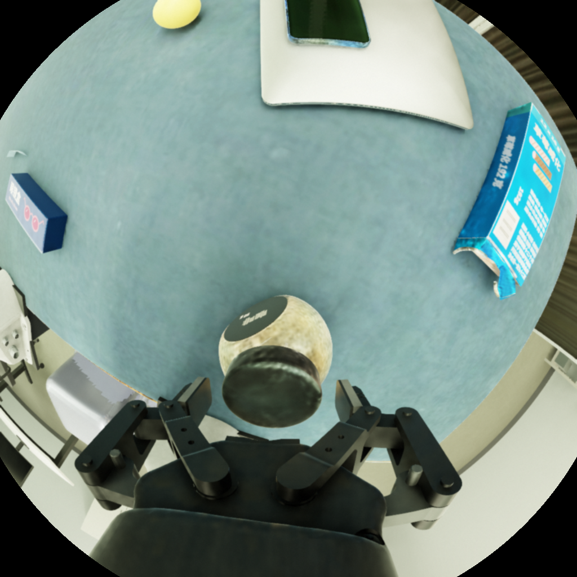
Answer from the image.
Before approaching the spot at 284,127, the arm must first move 1 centimetre right and 20 centimetres up.
From the end effector fingertips to the spot at 224,158 it is 19 centimetres.
In this image, the spot at 483,179 sits on the gripper's right.
In the gripper frame, the vertical correction needed to align with the spot at 483,179 is 19 centimetres up.
